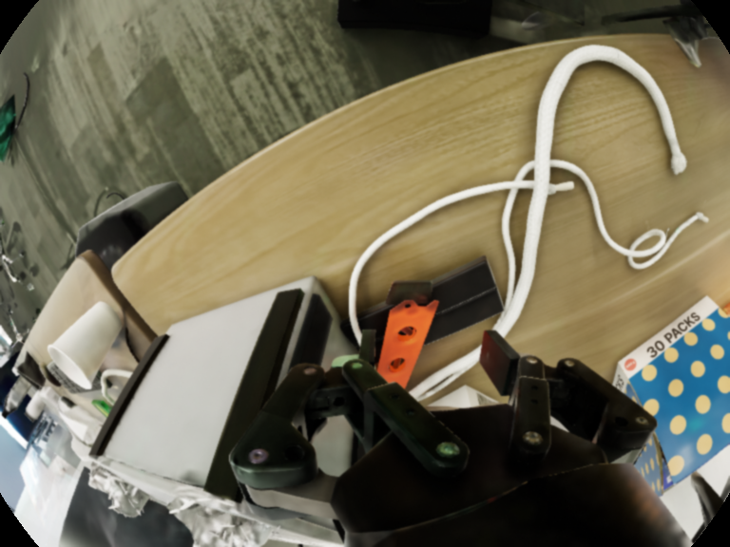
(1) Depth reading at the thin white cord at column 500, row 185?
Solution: 20.0 centimetres
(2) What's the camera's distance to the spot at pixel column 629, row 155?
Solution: 18.0 centimetres
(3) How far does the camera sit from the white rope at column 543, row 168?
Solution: 18.0 centimetres
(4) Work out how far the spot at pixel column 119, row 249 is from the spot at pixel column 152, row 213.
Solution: 16.9 centimetres
